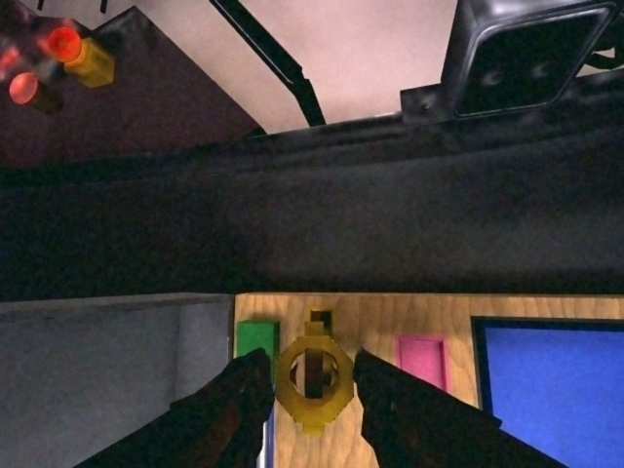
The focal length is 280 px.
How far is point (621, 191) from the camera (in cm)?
12.5
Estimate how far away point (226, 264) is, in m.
0.17
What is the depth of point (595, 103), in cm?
13.3
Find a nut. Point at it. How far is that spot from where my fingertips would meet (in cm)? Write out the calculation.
Where the fingertips would meet: pixel (314, 370), depth: about 9.7 cm
Nut: pixel (327, 409), depth: about 8.9 cm
Ahead = object depth - fingertip depth = 8.9 - 9.7 = -0.8 cm
Right of the fingertips: about 0.4 cm
Down from the fingertips: about 0.9 cm
Total distance = sqrt(ahead^2 + right^2 + down^2) = sqrt((-0.8)^2 + 0.4^2 + 0.9^2) = 1.3 cm
